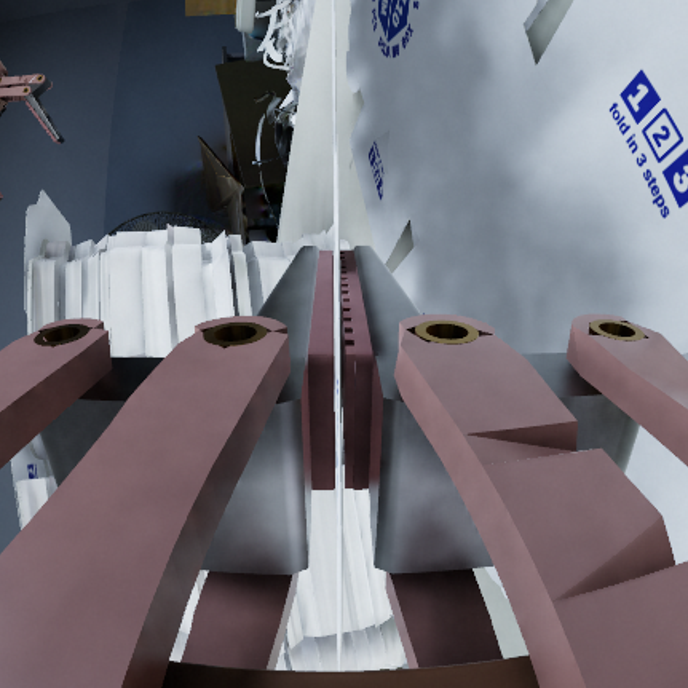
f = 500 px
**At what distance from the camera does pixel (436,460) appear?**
Approximately 4.6 centimeters

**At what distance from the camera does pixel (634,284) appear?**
Approximately 12.7 centimeters

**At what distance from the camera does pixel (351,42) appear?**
Approximately 32.6 centimeters

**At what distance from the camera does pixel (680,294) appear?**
Approximately 11.1 centimeters

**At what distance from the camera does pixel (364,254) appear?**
Approximately 9.9 centimeters

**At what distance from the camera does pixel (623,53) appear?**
Approximately 11.1 centimeters

